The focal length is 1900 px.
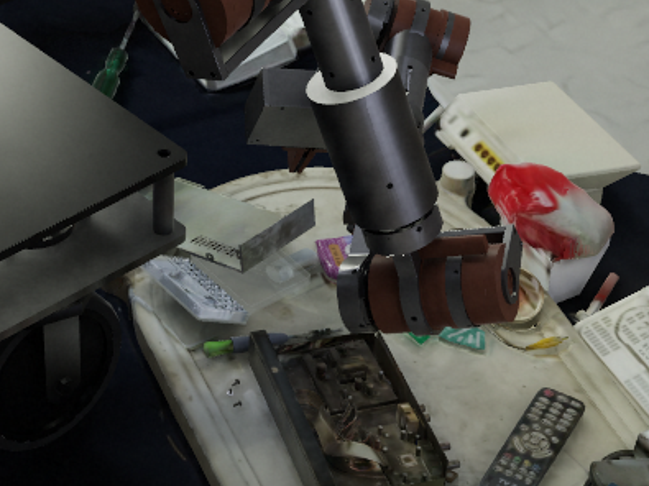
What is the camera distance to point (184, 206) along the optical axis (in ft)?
7.466

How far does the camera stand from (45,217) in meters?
1.677

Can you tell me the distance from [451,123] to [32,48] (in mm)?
672

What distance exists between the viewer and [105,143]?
1.769m

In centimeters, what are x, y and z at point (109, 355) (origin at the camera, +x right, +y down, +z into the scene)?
(-22.5, 11.8, 197.3)

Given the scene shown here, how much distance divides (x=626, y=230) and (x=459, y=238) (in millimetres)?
847

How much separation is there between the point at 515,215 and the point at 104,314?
20.44 inches

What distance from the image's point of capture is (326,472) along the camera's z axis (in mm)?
1899

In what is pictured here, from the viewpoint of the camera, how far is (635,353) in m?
2.105

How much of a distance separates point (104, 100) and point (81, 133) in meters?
0.058

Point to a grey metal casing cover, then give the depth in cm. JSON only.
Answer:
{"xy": [250, 227], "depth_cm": 220.9}

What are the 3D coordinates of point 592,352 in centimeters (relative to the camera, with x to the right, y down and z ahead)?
(29.6, 12.1, 212.1)

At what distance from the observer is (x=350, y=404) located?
6.610 feet

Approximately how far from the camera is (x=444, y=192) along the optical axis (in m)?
2.331

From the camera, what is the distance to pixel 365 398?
2033 millimetres
